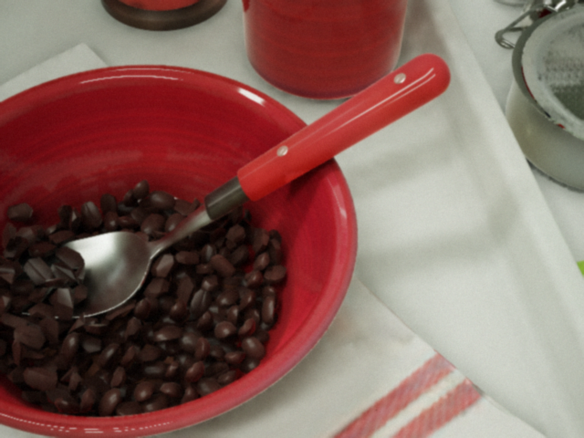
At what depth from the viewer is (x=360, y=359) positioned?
343 mm

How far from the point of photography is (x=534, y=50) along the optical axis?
40.8 cm

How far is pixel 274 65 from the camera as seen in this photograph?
42.8 centimetres

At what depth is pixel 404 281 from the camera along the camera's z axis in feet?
1.218

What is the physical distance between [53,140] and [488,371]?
196 millimetres

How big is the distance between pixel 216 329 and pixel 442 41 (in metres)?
0.192

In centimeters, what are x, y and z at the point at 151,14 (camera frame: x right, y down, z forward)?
(-7.3, -10.6, 46.5)

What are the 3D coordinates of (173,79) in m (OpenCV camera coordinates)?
(-0.048, -0.056, 0.361)

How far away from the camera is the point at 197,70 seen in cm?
36.1

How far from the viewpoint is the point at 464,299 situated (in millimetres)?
366

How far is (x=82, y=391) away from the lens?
1.042ft

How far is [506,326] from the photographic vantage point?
14.09 inches

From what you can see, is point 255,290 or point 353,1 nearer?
point 255,290

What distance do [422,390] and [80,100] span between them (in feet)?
0.579

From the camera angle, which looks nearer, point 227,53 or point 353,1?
point 353,1

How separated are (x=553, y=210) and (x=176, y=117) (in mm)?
173

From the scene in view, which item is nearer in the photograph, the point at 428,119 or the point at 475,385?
the point at 475,385
